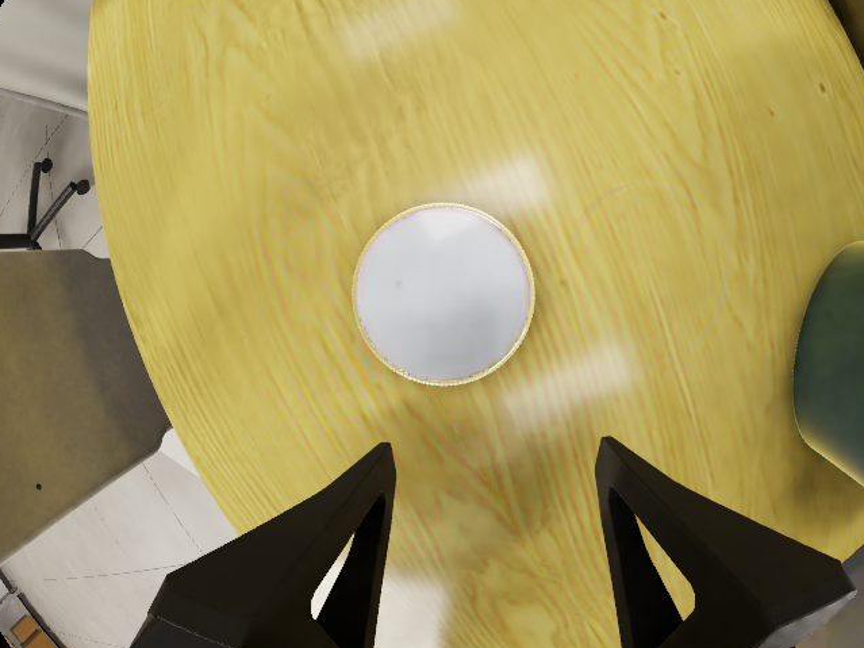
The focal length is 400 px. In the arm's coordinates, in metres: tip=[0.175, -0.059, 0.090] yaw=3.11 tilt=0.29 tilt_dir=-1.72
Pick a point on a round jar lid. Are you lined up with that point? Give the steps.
Round jar lid: pixel (437, 305)
Where the gripper would land: (485, 371)
Offset right in the image ≈ -0.022 m
Offset up in the image ≈ 0.035 m
Image right, in the arm's axes = (cos(yaw), sin(yaw)) = (cos(3.11), sin(3.11)) = (-1.000, 0.032)
Image up, in the arm's axes = (-sin(yaw), cos(yaw)) = (-0.032, -1.000)
Move = offset right × image right + offset up × image up = -0.022 × (-1.000, 0.032) + 0.035 × (-0.032, -1.000) = (0.021, -0.036) m
Target = tip + move = (0.175, -0.059) + (0.021, -0.036) = (0.196, -0.095) m
Length of the move = √(0.021² + (-0.036)²) = 0.042 m
Lined up (within 0.02 m)? 0.042 ≥ 0.02, so no
